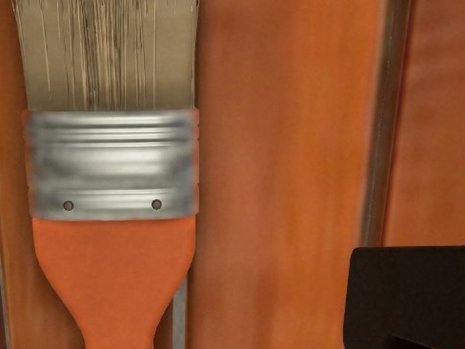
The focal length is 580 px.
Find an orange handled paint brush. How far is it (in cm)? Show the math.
Location: (102, 69)
Edges: (32, 221), (195, 221)
Size in pixels = 195 - 32 = 163 px
Actual size ≈ 3.4 cm
Depth = focal length × actual size / size in pixels = 580 × 3.4 / 163 = 12.1 cm
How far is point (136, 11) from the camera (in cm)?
10.9
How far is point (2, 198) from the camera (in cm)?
13.0
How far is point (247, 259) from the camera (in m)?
0.135
